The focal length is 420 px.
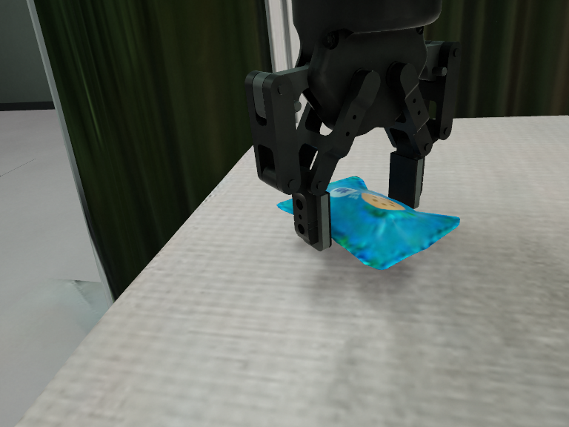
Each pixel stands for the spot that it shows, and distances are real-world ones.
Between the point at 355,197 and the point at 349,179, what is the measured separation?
61mm

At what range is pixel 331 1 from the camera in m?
0.187

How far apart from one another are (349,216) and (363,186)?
61 millimetres

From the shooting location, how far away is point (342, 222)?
0.837 feet

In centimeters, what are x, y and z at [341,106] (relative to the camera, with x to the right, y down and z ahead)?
(3.0, -5.5, 21.6)

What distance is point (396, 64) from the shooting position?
0.224 m

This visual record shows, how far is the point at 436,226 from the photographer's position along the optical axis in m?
0.248

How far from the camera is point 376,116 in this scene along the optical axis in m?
0.233

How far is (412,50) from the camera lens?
0.756ft

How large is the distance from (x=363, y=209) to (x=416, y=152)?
0.054 metres

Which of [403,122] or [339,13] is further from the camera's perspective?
[403,122]

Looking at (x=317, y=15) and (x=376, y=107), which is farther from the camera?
(x=376, y=107)

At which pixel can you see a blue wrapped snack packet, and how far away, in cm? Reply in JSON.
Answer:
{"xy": [375, 222], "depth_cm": 24.1}

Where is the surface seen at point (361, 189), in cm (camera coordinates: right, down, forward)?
(5.4, -1.7, 29.8)

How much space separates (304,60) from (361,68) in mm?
29

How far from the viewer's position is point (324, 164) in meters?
0.222

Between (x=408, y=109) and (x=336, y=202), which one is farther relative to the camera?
(x=336, y=202)

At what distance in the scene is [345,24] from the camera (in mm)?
189
